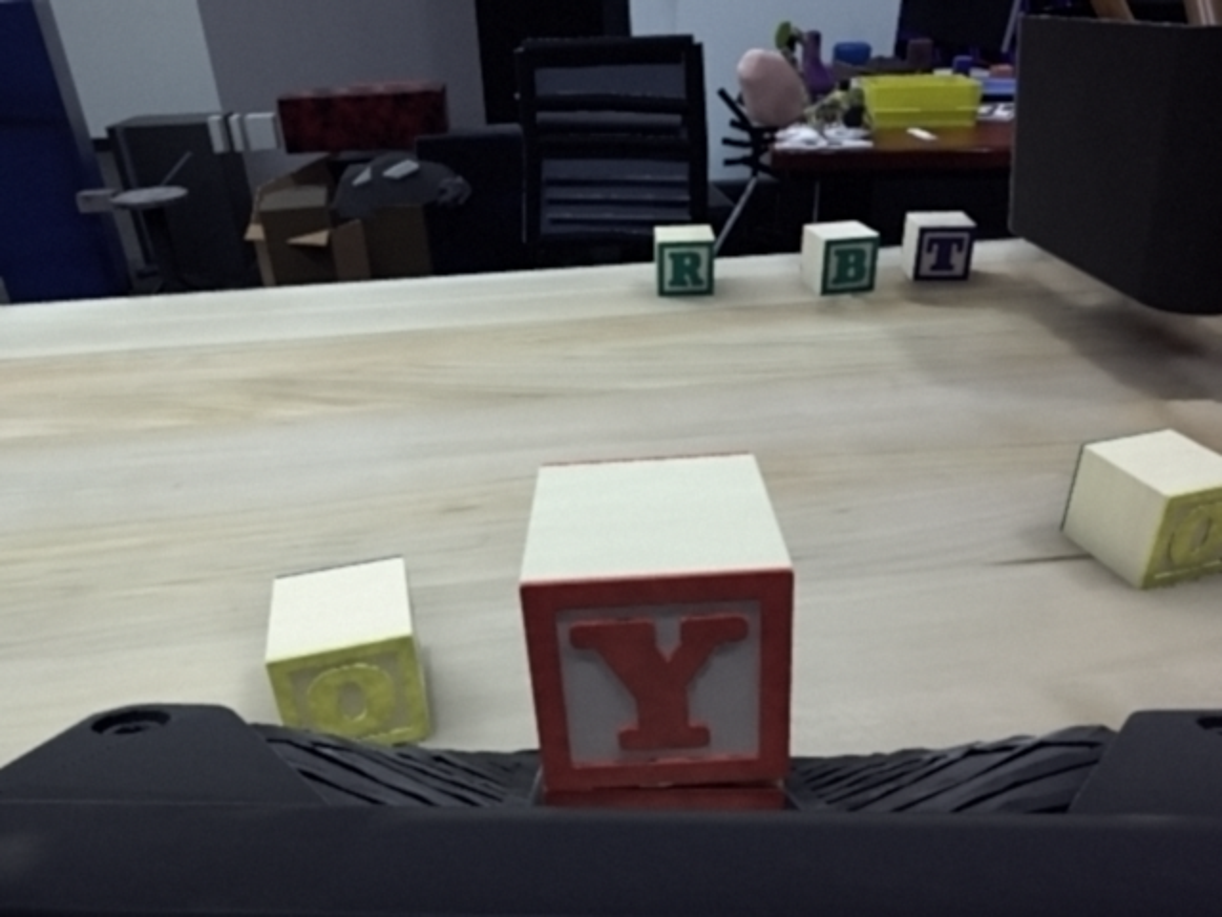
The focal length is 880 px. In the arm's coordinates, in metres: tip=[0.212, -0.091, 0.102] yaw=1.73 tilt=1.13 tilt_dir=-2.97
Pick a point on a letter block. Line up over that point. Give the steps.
Letter block: pixel (841, 245)
Where the gripper would land: (655, 815)
Offset right in the picture ≈ 0.109 m
Offset up in the picture ≈ 0.343 m
Picture right, in the arm's axes = (cos(yaw), sin(yaw)) = (cos(1.73), sin(1.73)) = (-0.159, 0.987)
Picture up, in the arm's axes = (-sin(yaw), cos(yaw)) = (-0.987, -0.159)
Move = offset right * picture right + offset up * picture up = 0.109 * (-0.159, 0.987) + 0.343 * (-0.987, -0.159) = (-0.356, 0.053) m
New position = tip + move = (0.212, -0.091) + (-0.356, 0.053) = (-0.144, -0.038) m
Length of the move = sqrt((-0.356)^2 + 0.053^2) = 0.360 m
Already lined up (within 0.02 m)? 0.360 >= 0.02, so no
